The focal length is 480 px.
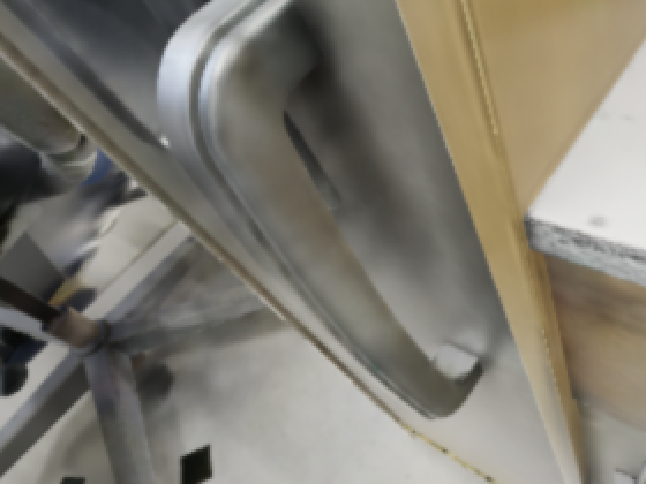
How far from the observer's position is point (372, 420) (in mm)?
687

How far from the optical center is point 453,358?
0.190 meters

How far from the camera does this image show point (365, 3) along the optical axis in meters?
0.082

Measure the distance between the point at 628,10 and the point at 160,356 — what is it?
3.302 ft

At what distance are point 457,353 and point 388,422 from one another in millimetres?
529

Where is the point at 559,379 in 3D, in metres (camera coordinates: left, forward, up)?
(-0.072, 0.127, -0.041)

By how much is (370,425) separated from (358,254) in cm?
57.1

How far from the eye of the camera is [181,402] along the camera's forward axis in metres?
0.895

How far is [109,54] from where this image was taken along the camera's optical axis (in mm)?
211

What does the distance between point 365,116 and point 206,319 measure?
77.5cm

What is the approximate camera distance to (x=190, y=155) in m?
0.098

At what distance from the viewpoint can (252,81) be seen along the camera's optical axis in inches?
3.67

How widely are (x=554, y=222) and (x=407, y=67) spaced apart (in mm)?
37

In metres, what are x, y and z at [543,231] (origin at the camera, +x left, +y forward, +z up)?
(-0.041, 0.080, 0.002)

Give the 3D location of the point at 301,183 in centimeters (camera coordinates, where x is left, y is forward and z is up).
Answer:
(0.2, 10.5, 1.1)

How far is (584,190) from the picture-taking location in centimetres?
7.9

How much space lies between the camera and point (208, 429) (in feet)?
2.712
